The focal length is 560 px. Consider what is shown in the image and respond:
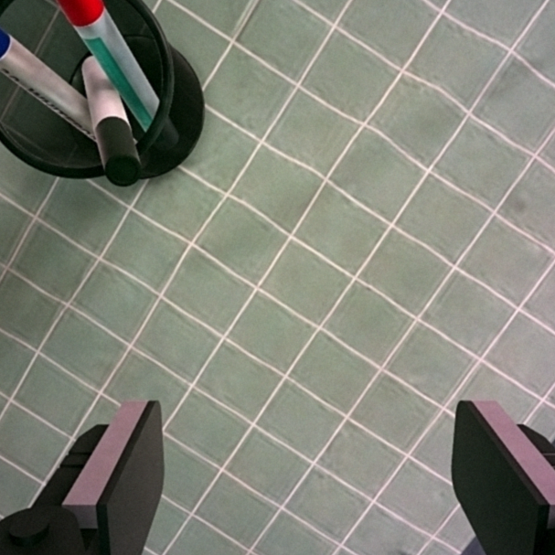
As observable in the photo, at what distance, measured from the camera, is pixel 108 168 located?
21.9 cm

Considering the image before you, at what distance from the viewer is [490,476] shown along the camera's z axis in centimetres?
10.1

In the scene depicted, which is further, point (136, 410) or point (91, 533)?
point (136, 410)

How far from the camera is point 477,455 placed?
0.107 metres

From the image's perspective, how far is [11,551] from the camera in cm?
7.2

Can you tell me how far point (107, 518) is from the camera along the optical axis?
0.083m

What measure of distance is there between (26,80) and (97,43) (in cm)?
3.7

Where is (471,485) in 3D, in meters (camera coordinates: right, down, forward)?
(0.038, 0.041, 0.111)

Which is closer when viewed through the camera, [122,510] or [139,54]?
[122,510]

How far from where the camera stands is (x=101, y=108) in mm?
256

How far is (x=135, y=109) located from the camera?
298 millimetres

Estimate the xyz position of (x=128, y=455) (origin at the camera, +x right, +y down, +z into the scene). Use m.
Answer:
(-0.025, 0.030, 0.095)

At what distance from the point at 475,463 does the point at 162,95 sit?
0.200 metres

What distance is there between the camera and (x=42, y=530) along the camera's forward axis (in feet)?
0.241

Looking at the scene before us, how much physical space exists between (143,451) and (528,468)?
67 mm

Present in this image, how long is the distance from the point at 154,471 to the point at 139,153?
0.558 ft

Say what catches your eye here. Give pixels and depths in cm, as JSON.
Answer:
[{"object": "white marker", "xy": [97, 96], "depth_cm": 27.0}]

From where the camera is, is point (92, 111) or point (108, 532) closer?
point (108, 532)
